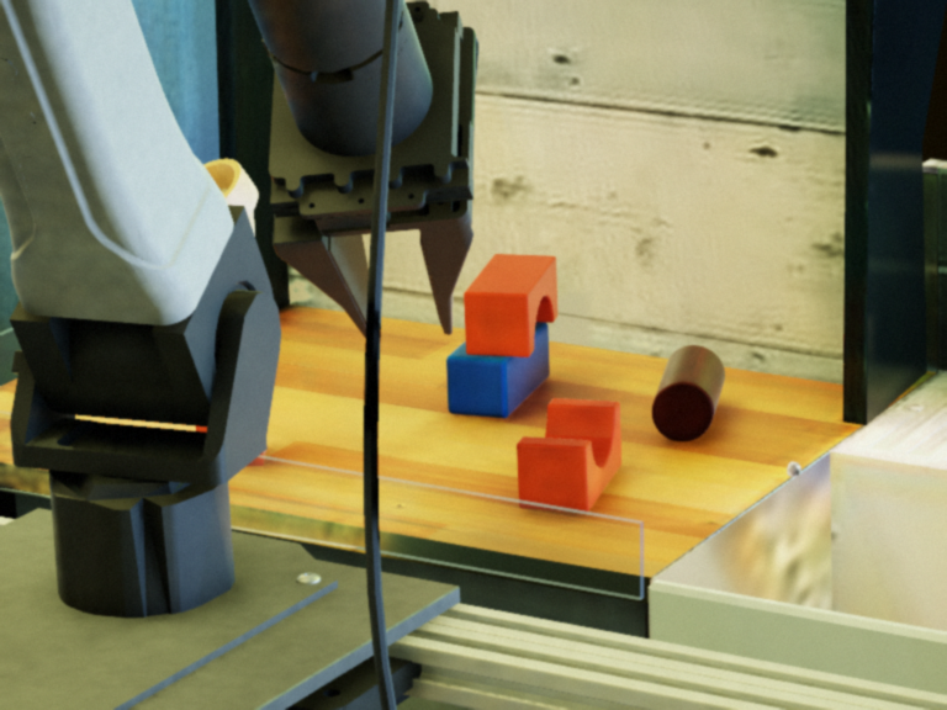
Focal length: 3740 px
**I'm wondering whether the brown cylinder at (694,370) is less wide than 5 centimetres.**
Yes

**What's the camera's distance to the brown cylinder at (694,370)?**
Estimated at 166 centimetres.

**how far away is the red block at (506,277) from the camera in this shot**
I'd estimate 170 centimetres.

